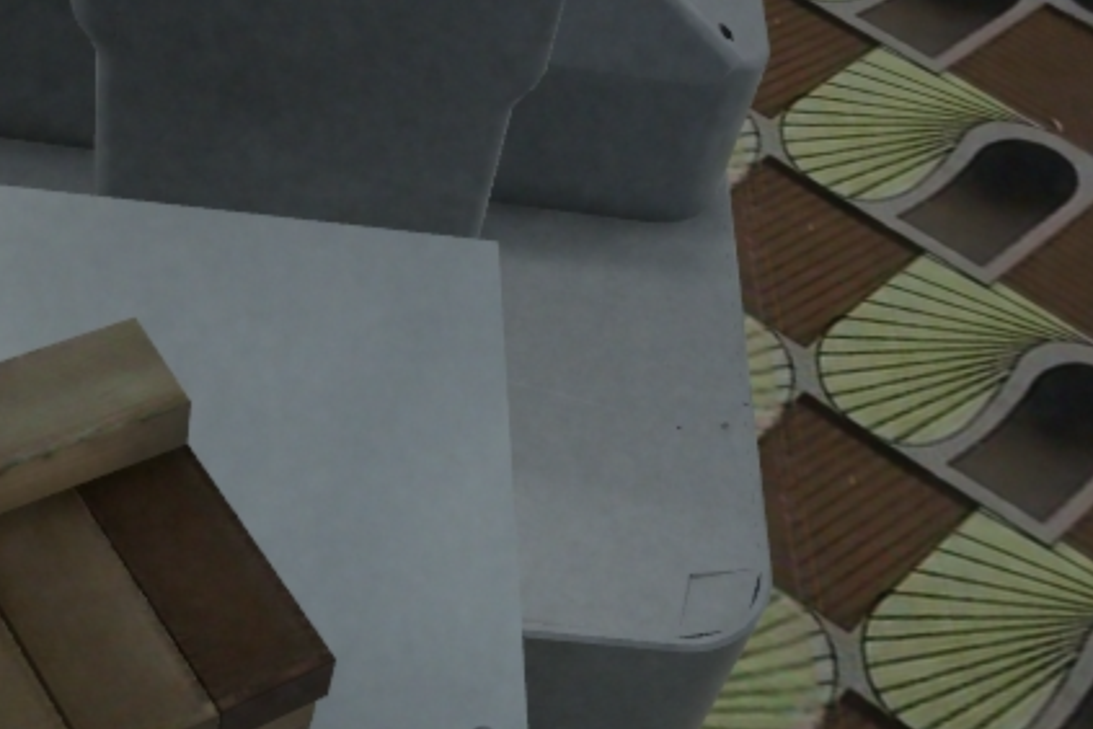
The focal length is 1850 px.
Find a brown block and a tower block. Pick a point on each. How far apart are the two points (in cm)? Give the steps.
Brown block: pixel (125, 412), depth ≈ 32.8 cm
Tower block: pixel (277, 676), depth ≈ 31.5 cm
Gap in the image plane ≈ 5.4 cm
Depth gap = 32.8 - 31.5 = 1.3 cm
Total distance = √(gap in the image plane² + depth gap²) = √(5.4² + 1.3²) = 5.6 cm
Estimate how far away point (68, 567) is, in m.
0.320
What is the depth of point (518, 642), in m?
0.497
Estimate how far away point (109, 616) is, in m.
0.316
